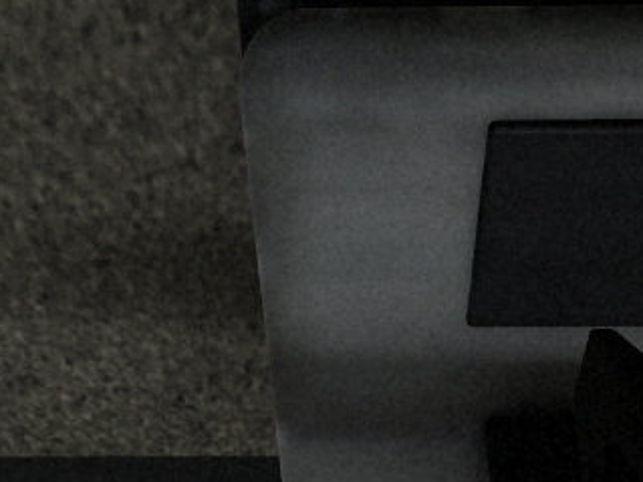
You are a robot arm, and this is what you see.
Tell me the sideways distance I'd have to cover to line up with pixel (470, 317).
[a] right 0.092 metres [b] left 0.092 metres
a
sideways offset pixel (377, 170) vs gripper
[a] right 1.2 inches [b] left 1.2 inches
a
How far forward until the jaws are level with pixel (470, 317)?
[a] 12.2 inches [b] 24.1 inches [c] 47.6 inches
a
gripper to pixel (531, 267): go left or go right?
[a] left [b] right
b
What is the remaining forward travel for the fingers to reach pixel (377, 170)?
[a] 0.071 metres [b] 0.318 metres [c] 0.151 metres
b
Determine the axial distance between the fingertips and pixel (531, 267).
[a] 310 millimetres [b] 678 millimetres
a
